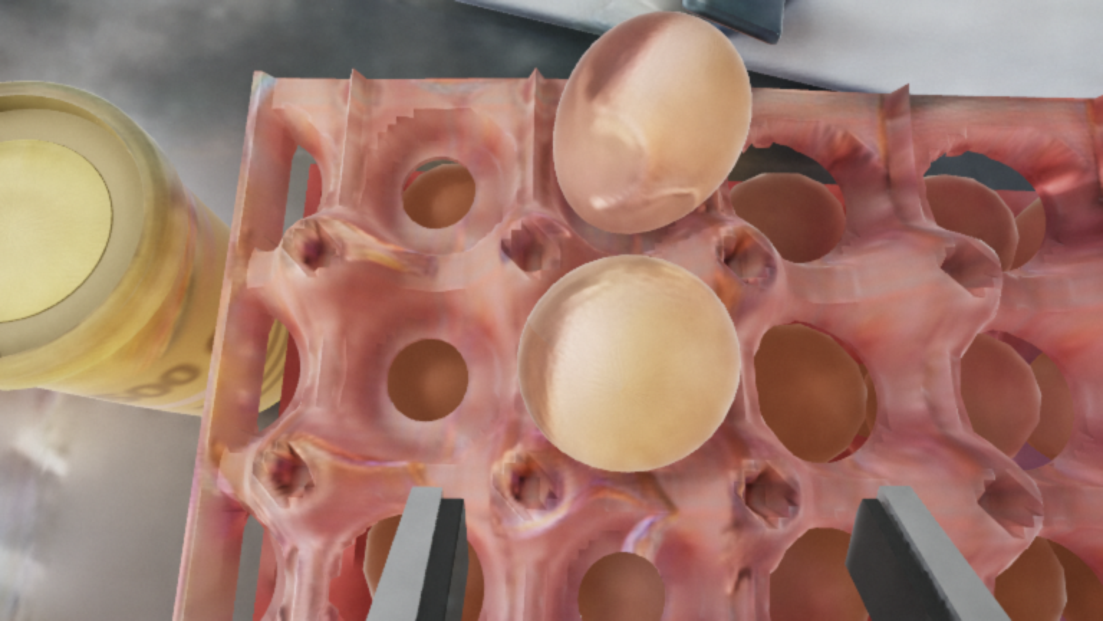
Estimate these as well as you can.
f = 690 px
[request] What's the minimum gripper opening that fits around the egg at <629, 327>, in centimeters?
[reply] 4.1
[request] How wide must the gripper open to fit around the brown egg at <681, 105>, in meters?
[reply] 0.039
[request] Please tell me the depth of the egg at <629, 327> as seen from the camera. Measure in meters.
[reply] 0.117
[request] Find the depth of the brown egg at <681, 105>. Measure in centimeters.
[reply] 13.4
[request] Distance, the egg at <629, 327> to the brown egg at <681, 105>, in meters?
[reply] 0.047
